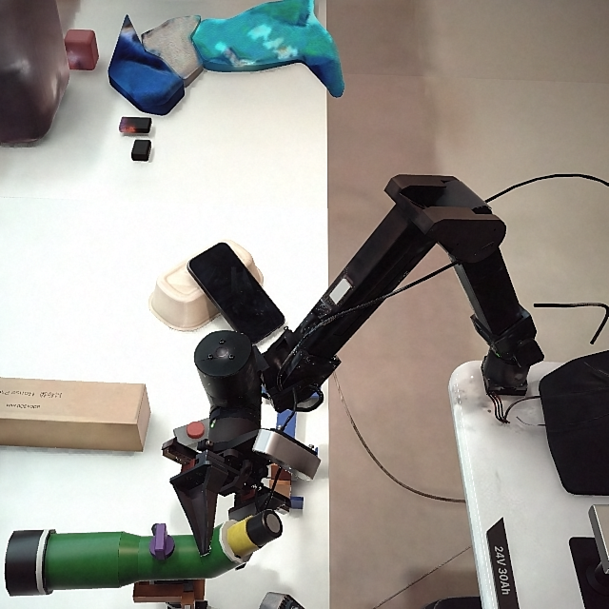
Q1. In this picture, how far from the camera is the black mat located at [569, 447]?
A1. about 107.0 centimeters

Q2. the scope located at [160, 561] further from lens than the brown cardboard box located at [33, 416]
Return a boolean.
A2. false

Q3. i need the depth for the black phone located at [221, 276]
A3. about 121.2 centimeters

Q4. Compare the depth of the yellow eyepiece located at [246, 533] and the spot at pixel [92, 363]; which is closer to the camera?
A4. the yellow eyepiece located at [246, 533]

